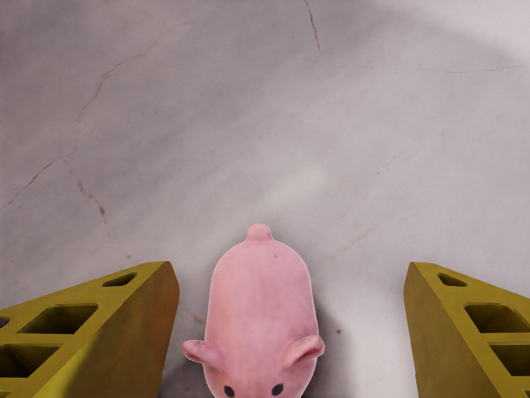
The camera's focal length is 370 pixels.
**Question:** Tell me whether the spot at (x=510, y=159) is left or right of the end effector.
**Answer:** right

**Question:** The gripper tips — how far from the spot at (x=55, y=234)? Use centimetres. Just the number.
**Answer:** 9.7

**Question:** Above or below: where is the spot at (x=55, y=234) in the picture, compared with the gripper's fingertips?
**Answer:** Above

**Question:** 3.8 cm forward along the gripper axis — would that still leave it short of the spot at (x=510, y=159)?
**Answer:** Yes

